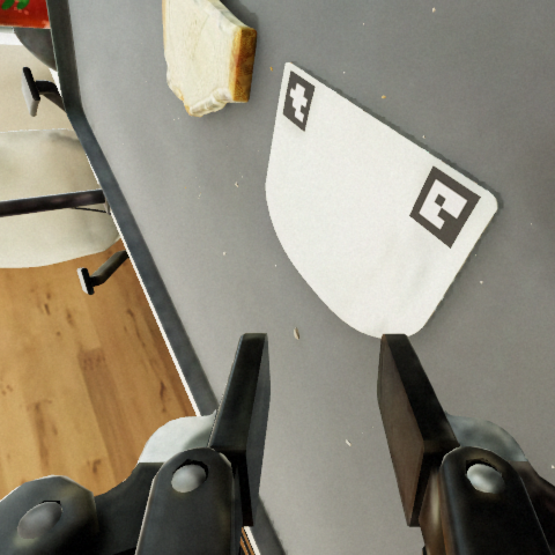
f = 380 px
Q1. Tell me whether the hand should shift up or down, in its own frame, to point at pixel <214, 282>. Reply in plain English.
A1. In the tool frame, pointing straight at pixel <214, 282> requires the gripper to move down.

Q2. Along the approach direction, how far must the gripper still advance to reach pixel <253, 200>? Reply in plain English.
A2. In the pointing direction, the distance still to close between the jaws and pixel <253, 200> is 0.149 meters.

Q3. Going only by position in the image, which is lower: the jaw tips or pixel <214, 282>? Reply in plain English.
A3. The jaw tips are lower in the image.

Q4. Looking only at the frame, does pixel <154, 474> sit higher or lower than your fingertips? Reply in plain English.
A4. Pixel <154, 474> is lower in the frame.

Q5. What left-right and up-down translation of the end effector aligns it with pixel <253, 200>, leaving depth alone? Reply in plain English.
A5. You point straight at pixel <253, 200> after moving 0.036 meters left and 0.008 meters up.

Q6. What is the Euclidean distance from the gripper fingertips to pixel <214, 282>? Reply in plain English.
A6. Pixel <214, 282> lies roughly 0.243 meters from the fingertips.

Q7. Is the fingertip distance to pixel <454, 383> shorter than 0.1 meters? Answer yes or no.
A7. Yes

